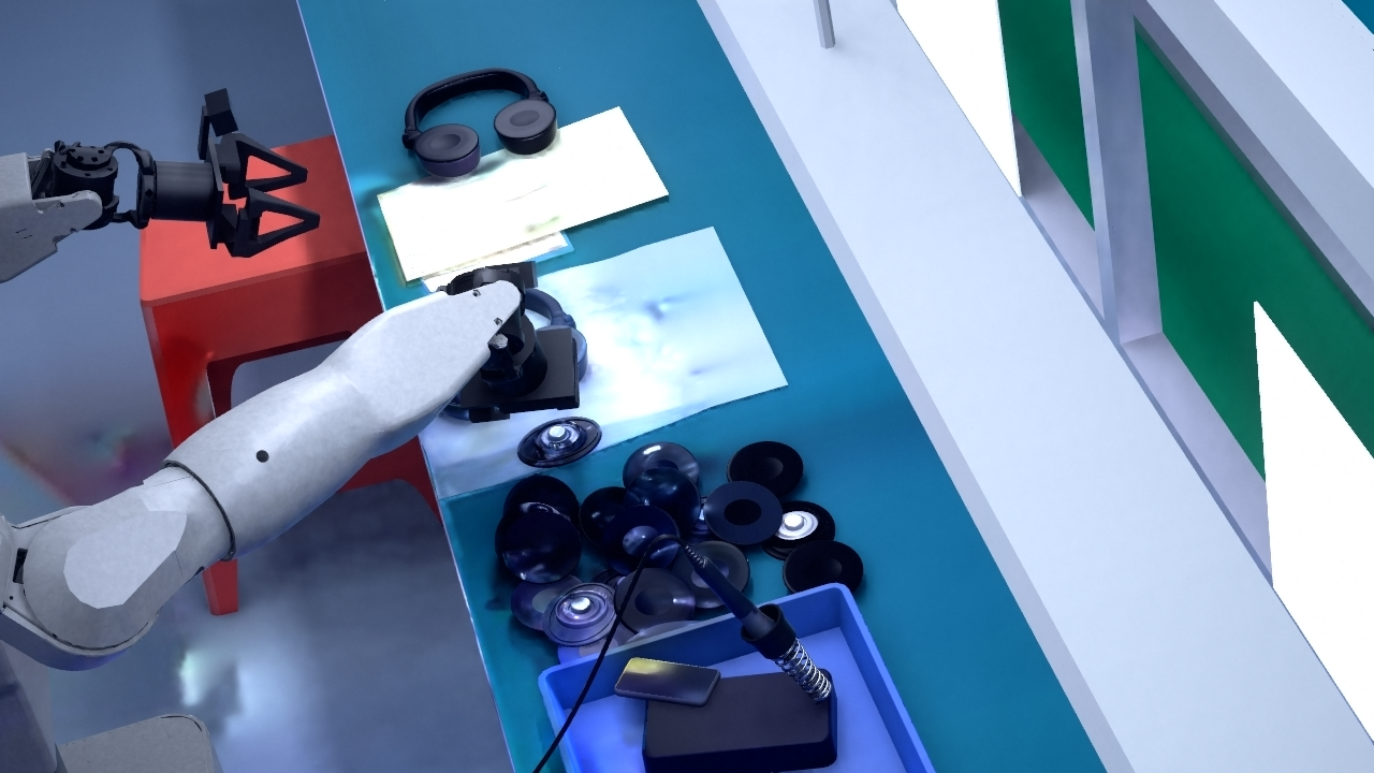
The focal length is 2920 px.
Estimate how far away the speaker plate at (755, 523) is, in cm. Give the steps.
Actual size ≈ 6.9 cm
Edges: (703, 513), (782, 513)
Size in the image = 782 - 703 = 79 px
Distance = focal length × actual size / size in the image = 2920 × 6.9 / 79 = 255.0 cm
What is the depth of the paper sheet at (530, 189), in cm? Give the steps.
Actual size ≈ 28.2 cm
Edges: (391, 238), (643, 150)
Size in the image = √((643 - 391)² + (238 - 150)²) = 267 px
Distance = focal length × actual size / size in the image = 2920 × 28.2 / 267 = 308.4 cm
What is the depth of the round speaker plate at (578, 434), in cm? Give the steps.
Actual size ≈ 8.2 cm
Edges: (517, 456), (601, 428)
Size in the image = √((601 - 517)² + (456 - 428)²) = 89 px
Distance = focal length × actual size / size in the image = 2920 × 8.2 / 89 = 269.0 cm
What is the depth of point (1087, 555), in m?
1.173
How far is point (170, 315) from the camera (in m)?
3.462
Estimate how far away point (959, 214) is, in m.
1.381
